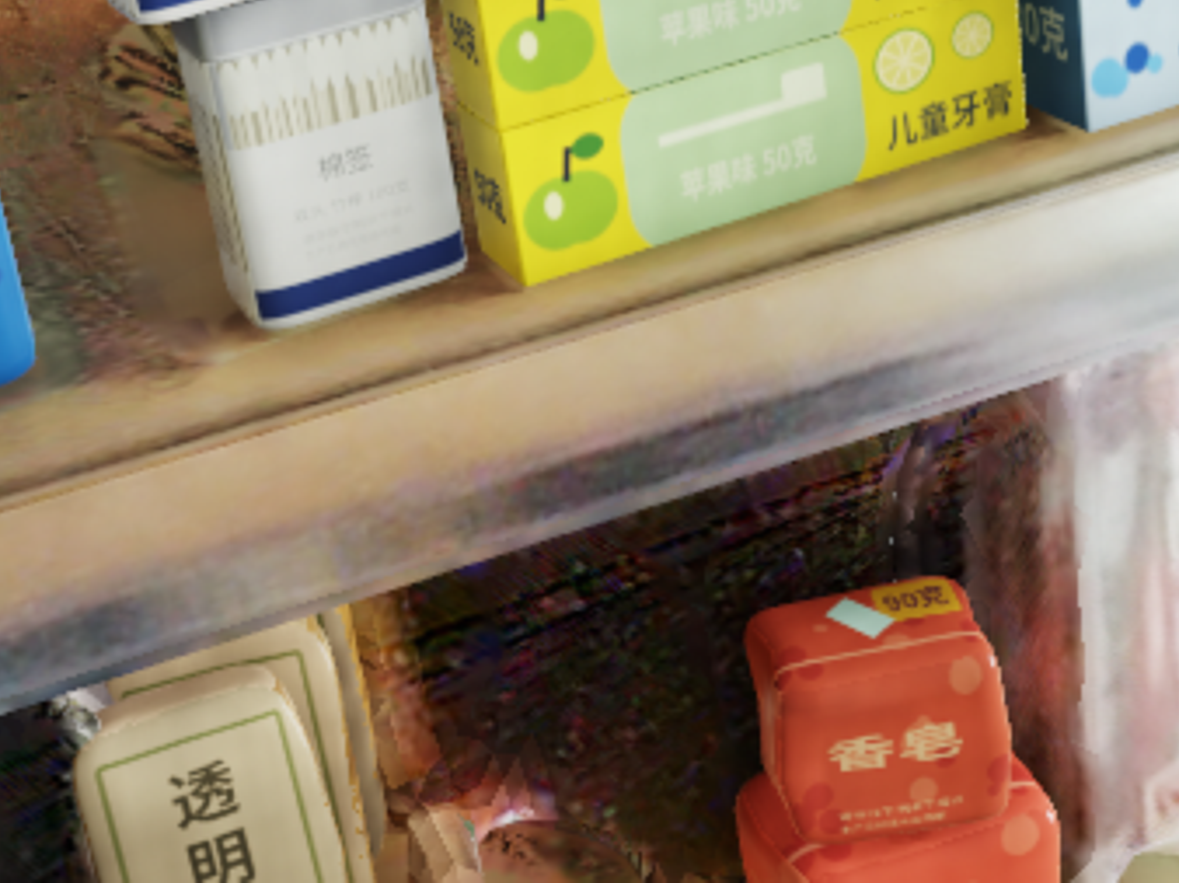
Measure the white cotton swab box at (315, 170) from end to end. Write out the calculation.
True span ≈ 6.0 cm
Edges: (206, 189), (449, 148)
Span in the image = sqrt((449 - 206)^2 + (189 - 148)^2) = 246 px
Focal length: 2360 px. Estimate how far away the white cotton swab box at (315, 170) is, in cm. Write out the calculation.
Depth = focal length * true span / span in the image = 2360 * 6.0 / 246 = 57.6 cm
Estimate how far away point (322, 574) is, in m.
0.53
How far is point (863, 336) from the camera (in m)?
0.56
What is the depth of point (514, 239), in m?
0.57
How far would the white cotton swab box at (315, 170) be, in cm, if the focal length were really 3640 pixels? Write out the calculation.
Depth = focal length * true span / span in the image = 3640 * 6.0 / 246 = 88.8 cm
